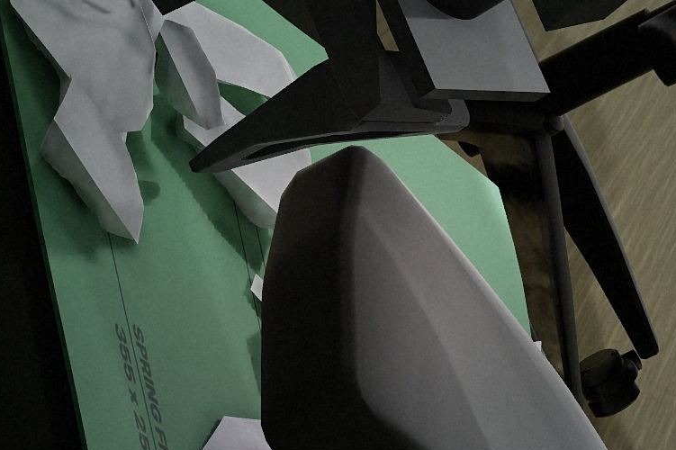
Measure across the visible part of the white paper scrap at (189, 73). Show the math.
Real size ≈ 1.8 cm
Endpoints: (159, 90), (210, 63)
Size in the image = √((210 − 159)² + (90 − 63)²) = 58 px
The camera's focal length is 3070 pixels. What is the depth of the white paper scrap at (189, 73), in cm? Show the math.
Depth = focal length × real size ÷ size in the image = 3070 × 1.8 ÷ 58 = 95.3 cm
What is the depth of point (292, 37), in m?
1.075
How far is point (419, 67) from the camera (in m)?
0.838
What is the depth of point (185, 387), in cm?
87.1
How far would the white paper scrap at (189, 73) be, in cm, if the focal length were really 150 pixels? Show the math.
Depth = focal length × real size ÷ size in the image = 150 × 1.8 ÷ 58 = 4.7 cm
